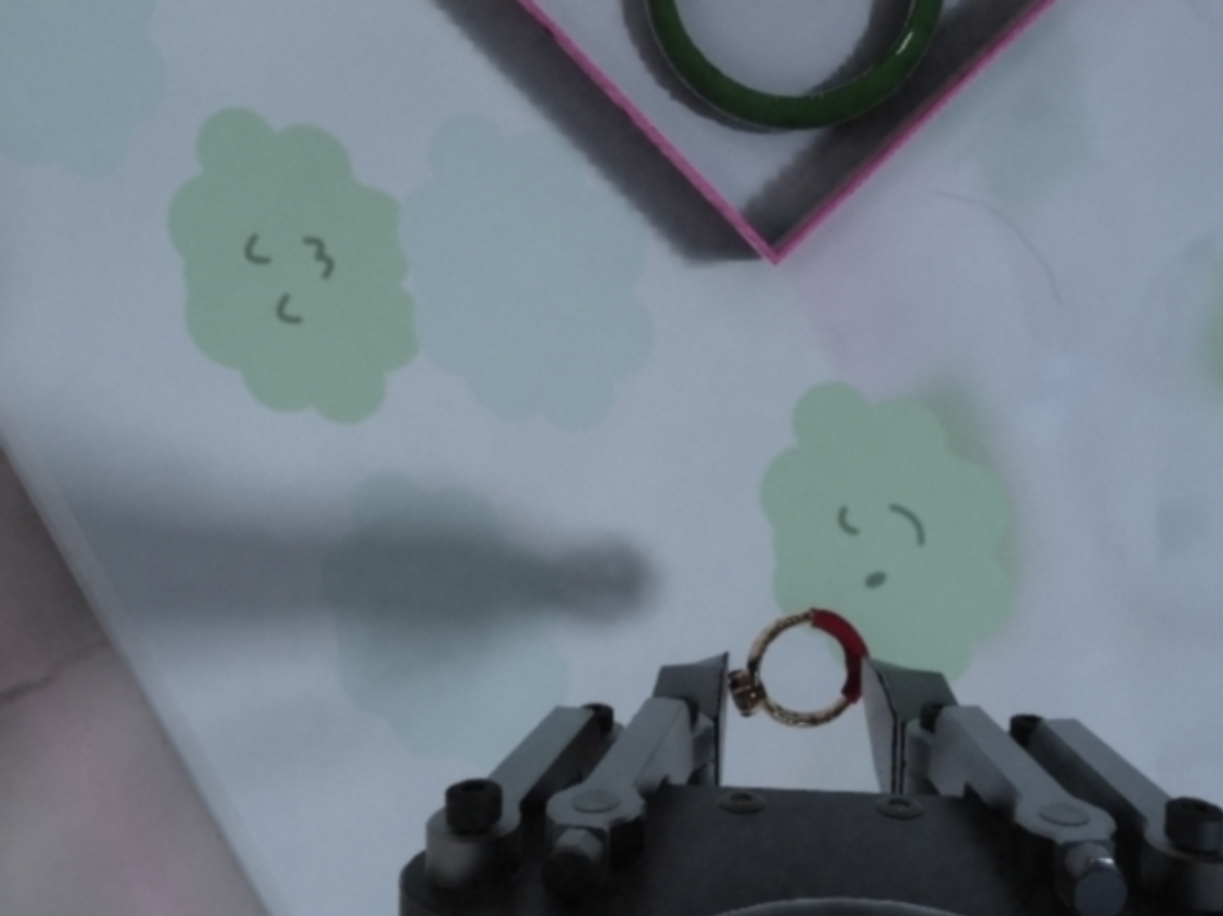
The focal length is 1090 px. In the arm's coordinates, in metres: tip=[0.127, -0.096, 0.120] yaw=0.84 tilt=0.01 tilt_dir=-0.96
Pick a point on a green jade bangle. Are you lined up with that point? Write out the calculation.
Green jade bangle: at (771, 114)
Where the gripper would land: (787, 588)
Offset right in the picture ≈ -0.007 m
Offset up in the picture ≈ 0.126 m
Picture right, in the arm's axes = (cos(yaw), sin(yaw)) = (cos(0.84), sin(0.84)) = (0.667, 0.745)
Picture up, in the arm's axes = (-sin(yaw), cos(yaw)) = (-0.745, 0.667)
Move = offset right · picture right + offset up · picture up = -0.007 · (0.667, 0.745) + 0.126 · (-0.745, 0.667) = (-0.099, 0.079) m
New position = tip + move = (0.127, -0.096) + (-0.099, 0.079) = (0.028, -0.017) m
Length of the move = √((-0.099)² + 0.079²) = 0.127 m
Lined up (within 0.02 m)? 0.127 ≥ 0.02, so no
